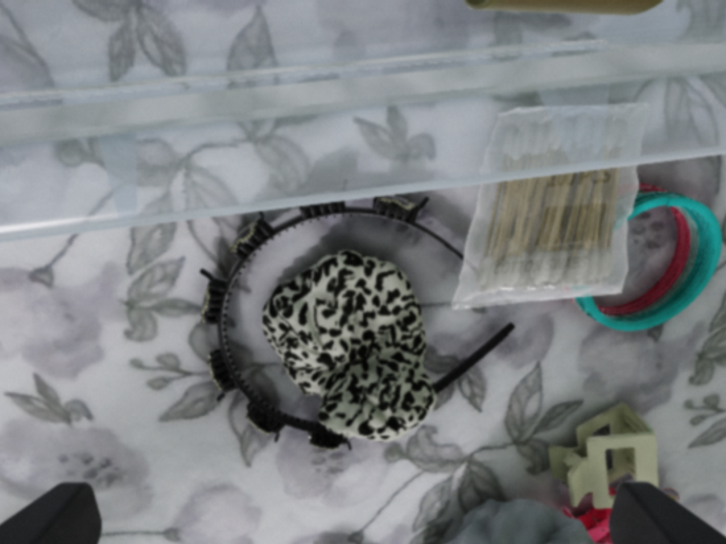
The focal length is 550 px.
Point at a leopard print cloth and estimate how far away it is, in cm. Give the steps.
Location: (314, 318)
Edge pixels: (311, 265), (410, 431)
Span in the image = √((410 - 311)² + (431 - 265)²) = 193 px
Real span ≈ 8.1 cm
Distance from the camera = focal length × real span / span in the image = 550 × 8.1 / 193 = 23.1 cm
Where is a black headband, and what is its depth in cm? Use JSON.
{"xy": [256, 406], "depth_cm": 25.9}
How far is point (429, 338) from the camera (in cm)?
27.7
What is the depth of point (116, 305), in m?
0.245
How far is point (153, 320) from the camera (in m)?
0.250
